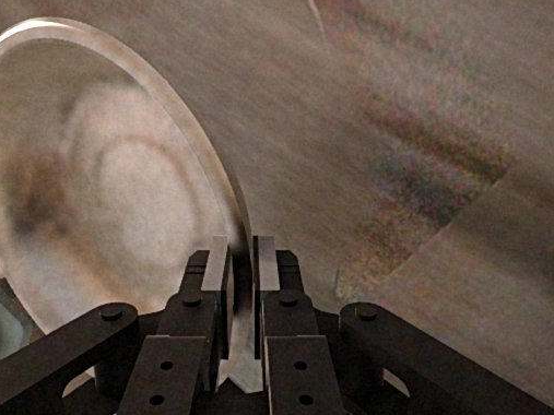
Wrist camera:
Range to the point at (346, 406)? 124 mm
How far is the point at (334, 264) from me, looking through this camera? 271 mm
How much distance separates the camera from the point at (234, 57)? 268 mm
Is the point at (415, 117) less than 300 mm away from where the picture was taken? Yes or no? yes
